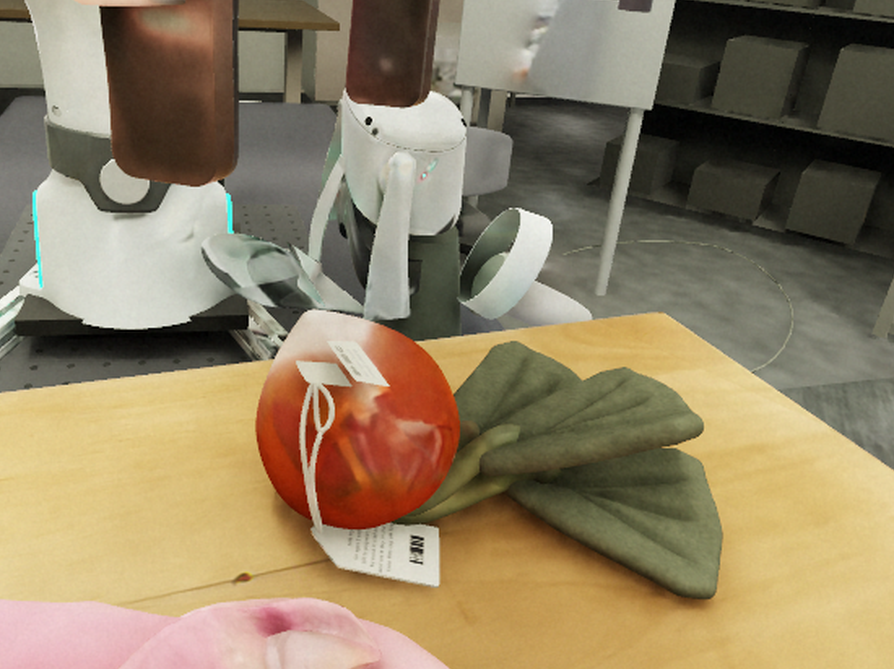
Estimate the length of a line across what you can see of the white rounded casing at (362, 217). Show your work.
Real size ~ 18.6 cm
Opposite edges: (279, 307), (459, 112)
Size in pixels = sqrt((459 - 279)**2 + (307 - 112)**2) = 265 px
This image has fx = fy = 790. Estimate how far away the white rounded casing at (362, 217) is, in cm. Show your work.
Distance = focal length * real size / size in pixels = 790 * 18.6 / 265 = 55.4 cm
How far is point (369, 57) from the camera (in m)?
0.208
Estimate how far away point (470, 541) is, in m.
0.298
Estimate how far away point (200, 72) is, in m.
0.123
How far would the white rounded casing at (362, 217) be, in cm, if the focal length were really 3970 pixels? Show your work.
Distance = focal length * real size / size in pixels = 3970 * 18.6 / 265 = 278.6 cm
